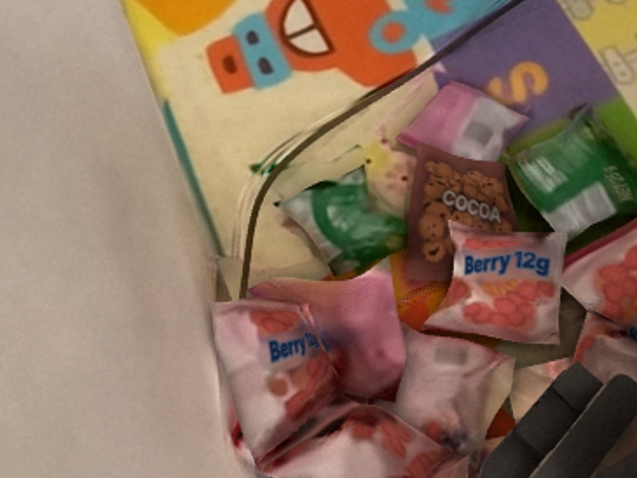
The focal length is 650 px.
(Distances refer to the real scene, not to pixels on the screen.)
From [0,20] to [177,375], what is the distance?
215 mm

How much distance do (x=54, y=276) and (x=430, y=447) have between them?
261mm

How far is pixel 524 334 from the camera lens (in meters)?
0.455

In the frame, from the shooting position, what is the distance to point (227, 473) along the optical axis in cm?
37.2

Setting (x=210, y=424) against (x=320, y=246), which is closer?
(x=210, y=424)

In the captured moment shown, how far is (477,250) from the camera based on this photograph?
463mm

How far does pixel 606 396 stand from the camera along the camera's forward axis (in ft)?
0.844

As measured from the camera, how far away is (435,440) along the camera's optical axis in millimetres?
449

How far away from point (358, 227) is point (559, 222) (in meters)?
0.150

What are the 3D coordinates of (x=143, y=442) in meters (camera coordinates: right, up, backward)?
(-0.077, -0.092, -0.308)

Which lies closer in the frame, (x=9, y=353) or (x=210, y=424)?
(x=9, y=353)

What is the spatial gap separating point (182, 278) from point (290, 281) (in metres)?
0.094

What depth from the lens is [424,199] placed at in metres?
0.488

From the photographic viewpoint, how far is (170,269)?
438 mm

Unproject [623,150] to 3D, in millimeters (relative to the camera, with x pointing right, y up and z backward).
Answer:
(236, 68, -478)

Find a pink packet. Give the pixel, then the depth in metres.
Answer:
(374, 332), 0.454 metres

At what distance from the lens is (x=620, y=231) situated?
0.449m

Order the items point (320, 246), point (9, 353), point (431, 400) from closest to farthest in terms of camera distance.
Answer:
point (9, 353) → point (431, 400) → point (320, 246)
